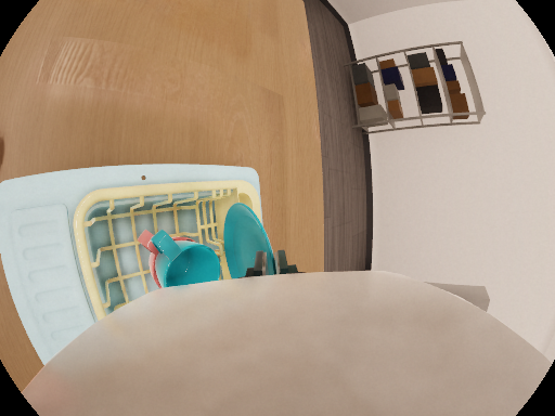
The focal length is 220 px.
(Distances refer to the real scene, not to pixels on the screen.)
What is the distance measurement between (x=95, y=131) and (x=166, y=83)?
0.12 meters

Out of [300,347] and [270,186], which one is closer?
[300,347]

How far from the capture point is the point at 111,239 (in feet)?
0.56

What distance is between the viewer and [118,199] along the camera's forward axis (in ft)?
0.45

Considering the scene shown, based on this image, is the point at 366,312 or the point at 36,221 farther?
the point at 36,221

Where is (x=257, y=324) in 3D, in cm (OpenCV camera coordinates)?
(-0.4, 2.3, 3.9)

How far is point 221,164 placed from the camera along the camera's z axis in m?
0.33

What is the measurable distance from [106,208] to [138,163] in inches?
3.21

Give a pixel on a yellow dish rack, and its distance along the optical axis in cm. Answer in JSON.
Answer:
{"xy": [248, 195], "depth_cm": 22.8}

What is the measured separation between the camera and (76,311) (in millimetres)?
100

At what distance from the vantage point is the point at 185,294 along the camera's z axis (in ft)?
0.20

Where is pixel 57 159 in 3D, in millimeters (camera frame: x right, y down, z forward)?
(-243, -54, 149)

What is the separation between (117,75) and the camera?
190 millimetres

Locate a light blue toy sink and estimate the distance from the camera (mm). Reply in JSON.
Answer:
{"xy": [49, 237], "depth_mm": 90}

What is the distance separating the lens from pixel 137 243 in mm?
191

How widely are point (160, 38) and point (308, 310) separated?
1.241 feet

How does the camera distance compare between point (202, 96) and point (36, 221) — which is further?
point (202, 96)

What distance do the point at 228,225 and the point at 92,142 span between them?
193mm

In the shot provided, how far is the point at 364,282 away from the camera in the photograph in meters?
0.06
